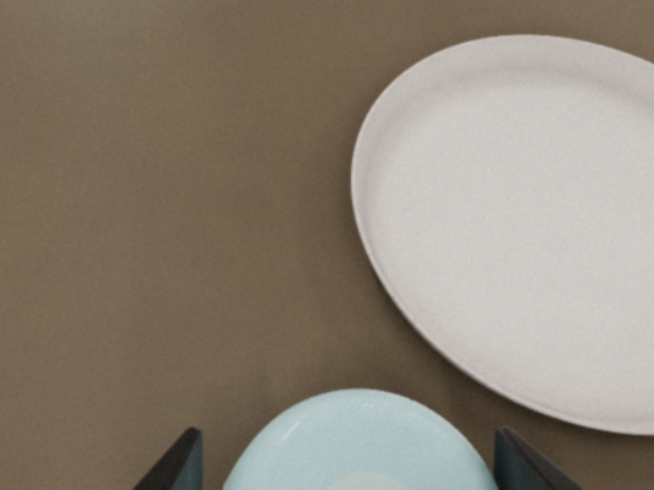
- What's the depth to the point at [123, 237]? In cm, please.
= 22.0
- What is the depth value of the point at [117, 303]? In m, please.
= 0.206
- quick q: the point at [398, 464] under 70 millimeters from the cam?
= no
